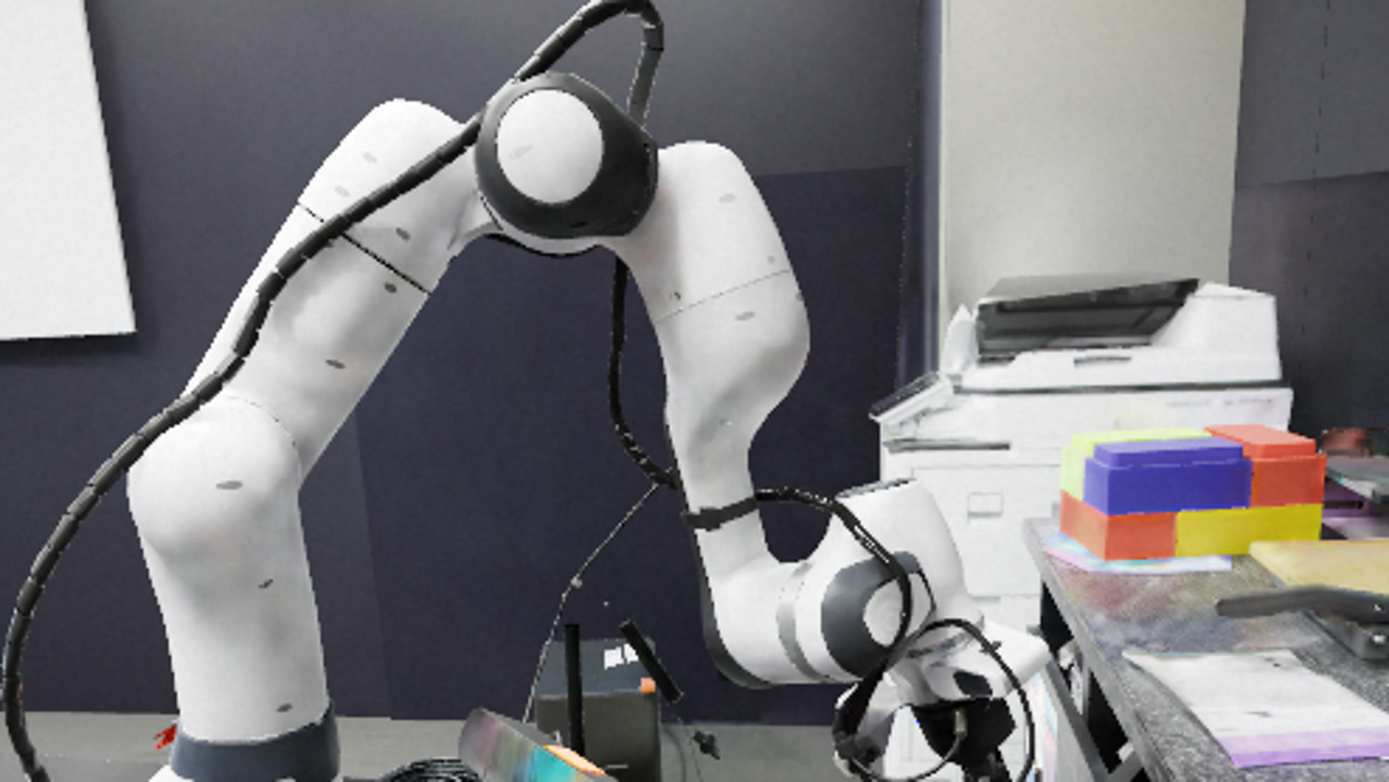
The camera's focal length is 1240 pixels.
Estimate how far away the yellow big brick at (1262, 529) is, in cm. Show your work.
Physical span ≈ 19.4 cm
Edge pixels: (1175, 534), (1320, 526)
Span in pixels = sqrt((1320 - 1175)^2 + (534 - 526)^2) = 145 px
Distance from the camera = focal length * physical span / span in pixels = 1240 * 19.4 / 145 = 165.9 cm
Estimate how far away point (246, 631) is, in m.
0.89
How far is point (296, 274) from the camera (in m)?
0.85
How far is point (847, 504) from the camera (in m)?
0.96
